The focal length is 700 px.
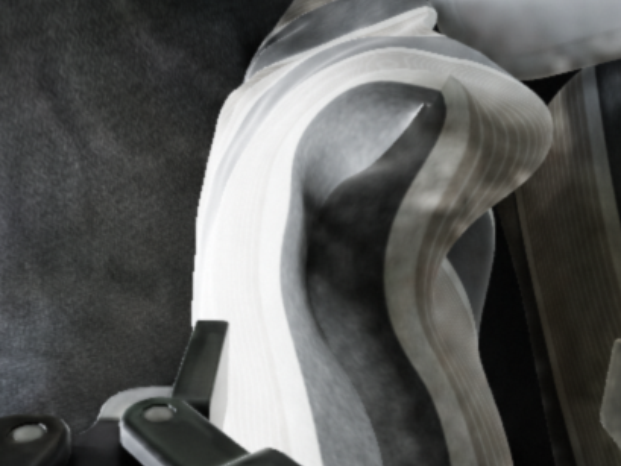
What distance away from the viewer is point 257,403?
21.7cm

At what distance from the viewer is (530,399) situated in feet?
2.14

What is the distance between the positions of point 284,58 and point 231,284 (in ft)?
0.77

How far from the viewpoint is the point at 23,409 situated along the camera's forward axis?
477 mm

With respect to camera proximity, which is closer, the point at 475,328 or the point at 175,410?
the point at 175,410

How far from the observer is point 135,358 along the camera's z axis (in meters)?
0.52

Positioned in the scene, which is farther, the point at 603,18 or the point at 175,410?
the point at 603,18

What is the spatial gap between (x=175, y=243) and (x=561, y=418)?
0.967 ft

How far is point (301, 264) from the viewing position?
162 millimetres

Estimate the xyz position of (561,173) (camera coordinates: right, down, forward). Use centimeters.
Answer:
(14.4, -3.4, 40.7)

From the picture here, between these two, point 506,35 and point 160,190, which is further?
point 160,190

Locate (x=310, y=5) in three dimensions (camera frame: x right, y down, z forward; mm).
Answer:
(0, -152, 469)

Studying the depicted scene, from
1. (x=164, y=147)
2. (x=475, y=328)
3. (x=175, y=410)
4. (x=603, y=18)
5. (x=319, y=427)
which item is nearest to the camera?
(x=175, y=410)

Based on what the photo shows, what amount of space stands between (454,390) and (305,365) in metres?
0.05

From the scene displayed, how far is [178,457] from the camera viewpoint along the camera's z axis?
0.10 meters

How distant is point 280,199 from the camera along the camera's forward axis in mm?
161

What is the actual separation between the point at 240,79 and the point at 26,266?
7.13 inches

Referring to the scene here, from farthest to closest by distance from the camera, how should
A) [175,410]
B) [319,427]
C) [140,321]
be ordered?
1. [140,321]
2. [319,427]
3. [175,410]

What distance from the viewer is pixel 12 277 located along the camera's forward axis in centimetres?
43.0

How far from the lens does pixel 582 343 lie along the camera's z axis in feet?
1.43

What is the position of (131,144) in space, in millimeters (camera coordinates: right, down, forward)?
(-110, -54, 430)

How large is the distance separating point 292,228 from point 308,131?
0.02 metres

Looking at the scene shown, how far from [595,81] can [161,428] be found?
0.35 metres
